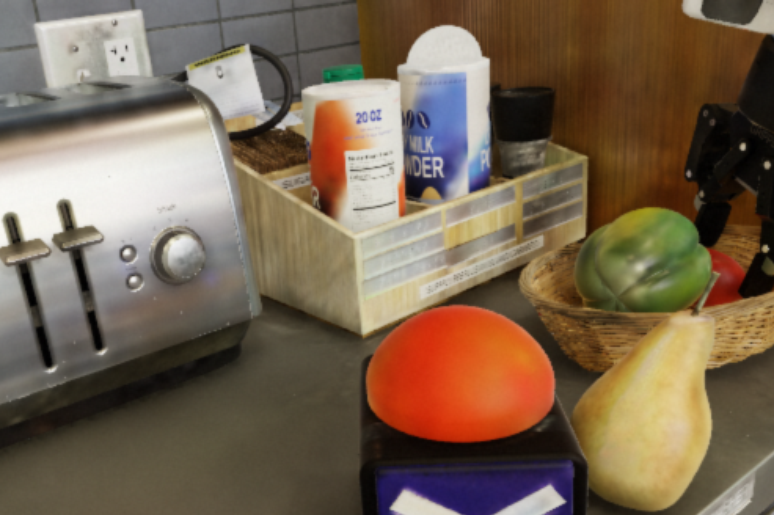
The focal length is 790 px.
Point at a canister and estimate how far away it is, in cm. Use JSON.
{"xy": [363, 182], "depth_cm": 60.7}
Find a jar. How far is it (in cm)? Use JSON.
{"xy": [526, 142], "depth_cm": 72.6}
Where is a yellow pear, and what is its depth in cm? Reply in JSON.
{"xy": [641, 457], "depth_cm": 37.4}
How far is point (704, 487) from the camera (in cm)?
41.6
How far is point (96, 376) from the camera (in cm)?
53.2
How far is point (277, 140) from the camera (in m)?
0.754
